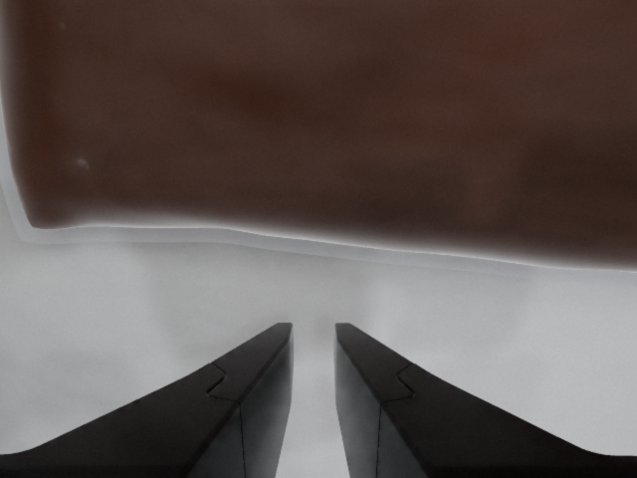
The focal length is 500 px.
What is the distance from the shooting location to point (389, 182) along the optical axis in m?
0.105

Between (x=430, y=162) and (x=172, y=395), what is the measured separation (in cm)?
6.4

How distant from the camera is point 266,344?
3.99 inches

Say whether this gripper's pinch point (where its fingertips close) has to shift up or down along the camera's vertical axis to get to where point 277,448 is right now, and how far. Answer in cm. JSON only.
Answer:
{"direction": "down", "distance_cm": 1.8}

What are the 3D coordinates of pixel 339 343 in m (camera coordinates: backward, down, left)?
(-0.104, 0.022, -0.004)

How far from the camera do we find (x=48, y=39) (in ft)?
0.333

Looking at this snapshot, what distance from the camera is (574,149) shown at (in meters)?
0.097

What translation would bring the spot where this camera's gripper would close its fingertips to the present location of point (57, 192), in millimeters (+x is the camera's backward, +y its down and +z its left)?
(-7, -36, 68)

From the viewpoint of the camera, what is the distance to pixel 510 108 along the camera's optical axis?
0.302ft

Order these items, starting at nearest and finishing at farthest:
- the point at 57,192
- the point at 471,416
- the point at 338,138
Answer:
the point at 471,416
the point at 338,138
the point at 57,192

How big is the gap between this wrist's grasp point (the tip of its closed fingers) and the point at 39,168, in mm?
82

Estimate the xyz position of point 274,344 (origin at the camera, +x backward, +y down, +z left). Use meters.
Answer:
(-0.101, 0.021, 0.009)

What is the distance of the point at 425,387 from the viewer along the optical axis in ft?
0.248

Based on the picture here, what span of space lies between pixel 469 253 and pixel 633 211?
0.129 ft

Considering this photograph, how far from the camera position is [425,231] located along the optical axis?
0.391 feet

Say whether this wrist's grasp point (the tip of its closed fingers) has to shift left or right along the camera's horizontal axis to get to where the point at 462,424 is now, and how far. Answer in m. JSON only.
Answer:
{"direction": "right", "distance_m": 0.019}

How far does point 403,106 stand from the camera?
3.65 inches

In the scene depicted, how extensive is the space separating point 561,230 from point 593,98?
1.31 inches

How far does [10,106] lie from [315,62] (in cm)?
8.2

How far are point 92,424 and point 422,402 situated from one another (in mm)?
43

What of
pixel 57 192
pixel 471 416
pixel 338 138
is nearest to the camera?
pixel 471 416

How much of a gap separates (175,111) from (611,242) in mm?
101

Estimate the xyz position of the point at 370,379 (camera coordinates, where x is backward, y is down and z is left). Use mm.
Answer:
(-79, 22, -8)

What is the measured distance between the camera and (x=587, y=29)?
0.085 m

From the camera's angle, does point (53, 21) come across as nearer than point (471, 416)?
No

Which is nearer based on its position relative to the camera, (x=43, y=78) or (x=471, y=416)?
(x=471, y=416)

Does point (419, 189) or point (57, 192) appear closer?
point (419, 189)
